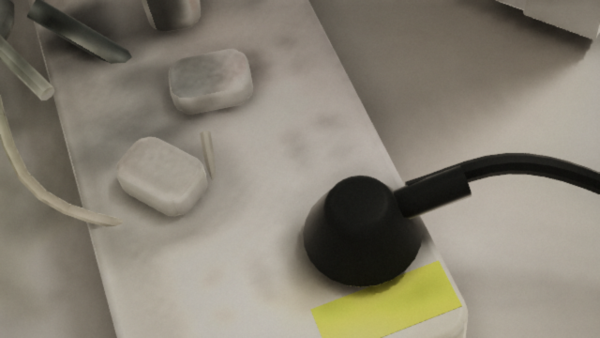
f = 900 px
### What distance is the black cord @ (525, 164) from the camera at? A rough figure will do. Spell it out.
Eleven inches.

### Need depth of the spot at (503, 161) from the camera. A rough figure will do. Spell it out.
Eleven inches.

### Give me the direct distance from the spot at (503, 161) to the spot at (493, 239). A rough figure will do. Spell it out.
Two inches.

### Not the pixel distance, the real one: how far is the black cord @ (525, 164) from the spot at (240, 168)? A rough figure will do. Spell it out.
Four inches.

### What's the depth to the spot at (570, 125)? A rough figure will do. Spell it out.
Fourteen inches.

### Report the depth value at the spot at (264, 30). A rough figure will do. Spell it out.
Fourteen inches.

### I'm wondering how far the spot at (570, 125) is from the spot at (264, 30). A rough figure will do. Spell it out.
Five inches.

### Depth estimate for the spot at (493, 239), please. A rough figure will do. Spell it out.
Thirteen inches.

